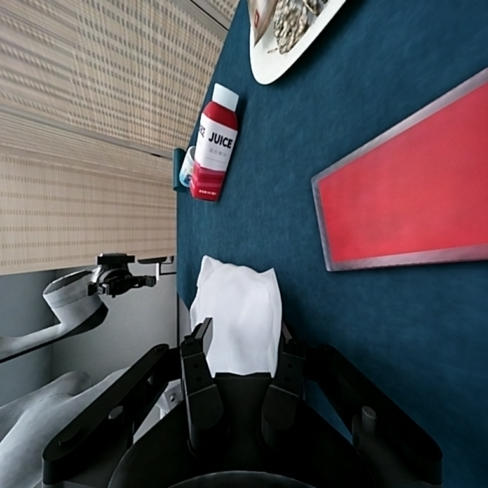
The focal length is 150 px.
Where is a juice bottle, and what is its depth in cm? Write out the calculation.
Location: (208, 179)
Endpoints: (196, 148), (230, 154)
Size in pixels = sqrt((230 - 196)^2 + (154 - 148)^2) = 35 px
Physical size ≈ 6.9 cm
Distance from the camera = focal length * physical size / size in pixels = 150 * 6.9 / 35 = 29.6 cm
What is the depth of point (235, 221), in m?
0.285
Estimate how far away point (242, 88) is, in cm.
26.4
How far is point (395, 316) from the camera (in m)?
0.097
